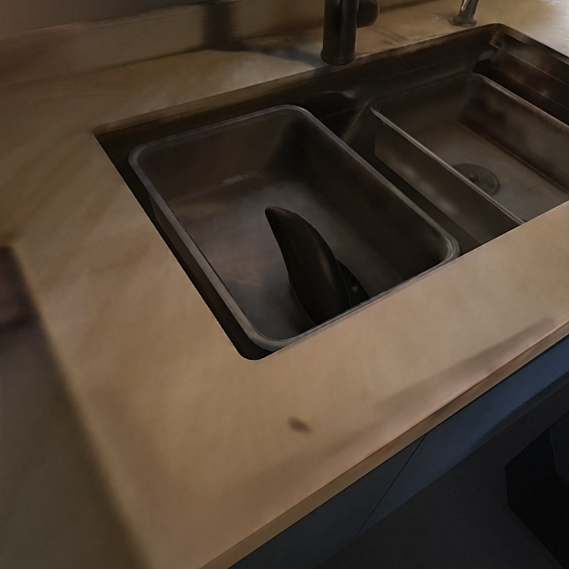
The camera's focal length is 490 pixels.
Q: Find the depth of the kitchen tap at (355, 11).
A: 66.2 centimeters
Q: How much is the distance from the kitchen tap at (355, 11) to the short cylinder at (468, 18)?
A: 26.8 centimeters
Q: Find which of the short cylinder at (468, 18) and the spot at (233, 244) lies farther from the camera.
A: the short cylinder at (468, 18)
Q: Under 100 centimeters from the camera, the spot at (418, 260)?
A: yep
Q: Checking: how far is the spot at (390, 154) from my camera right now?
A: 77.3 centimeters
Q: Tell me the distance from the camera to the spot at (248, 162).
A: 69.8 centimeters
